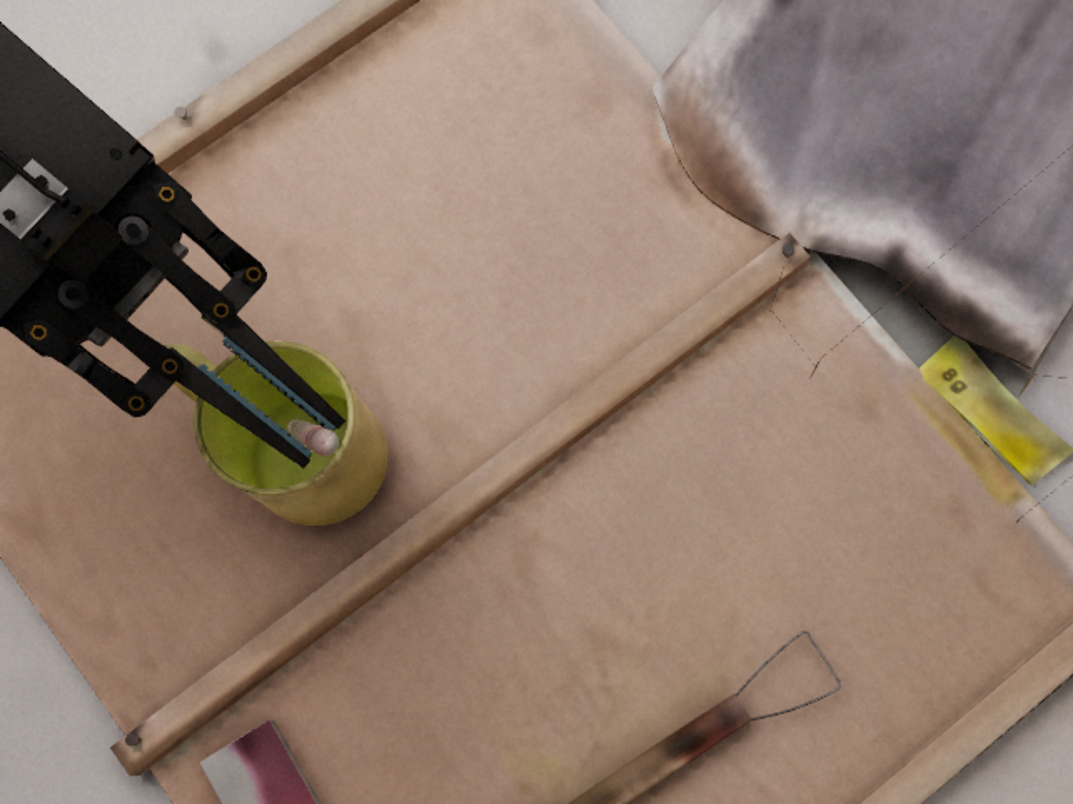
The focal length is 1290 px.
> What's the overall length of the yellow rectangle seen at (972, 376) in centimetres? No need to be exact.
9
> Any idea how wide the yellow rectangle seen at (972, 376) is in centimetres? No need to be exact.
3
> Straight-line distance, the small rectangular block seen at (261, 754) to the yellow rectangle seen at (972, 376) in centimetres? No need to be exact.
44
